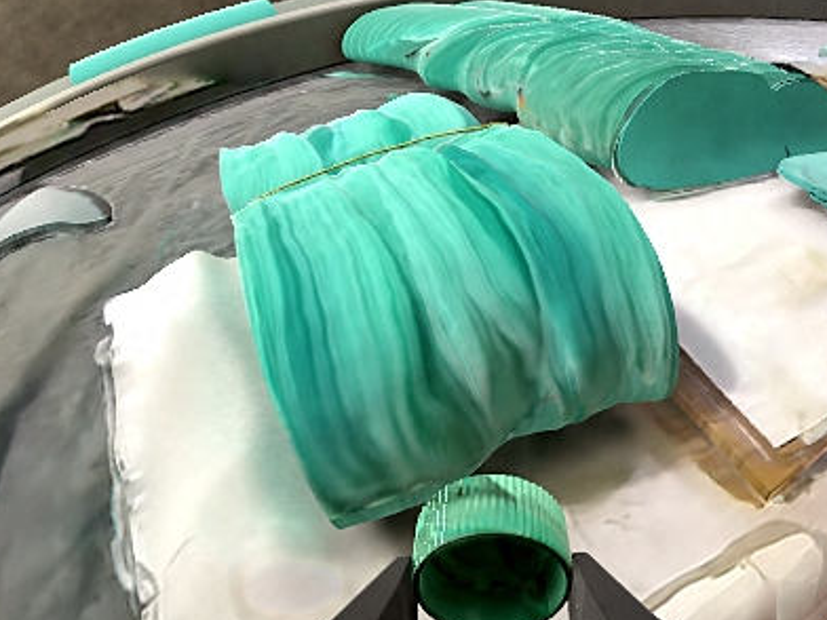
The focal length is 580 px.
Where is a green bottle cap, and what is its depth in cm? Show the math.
Pixel: (477, 524)
Opposite edges: (413, 554), (571, 554)
Size in the image = 571 - 413 = 158 px
Real size ~ 2.9 cm
Distance = focal length * real size / size in the image = 580 * 2.9 / 158 = 10.6 cm
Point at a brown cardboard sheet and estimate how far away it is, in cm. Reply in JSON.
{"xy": [743, 456], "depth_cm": 17.7}
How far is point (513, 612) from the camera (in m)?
0.12
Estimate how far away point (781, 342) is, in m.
0.20
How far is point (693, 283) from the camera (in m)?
0.23
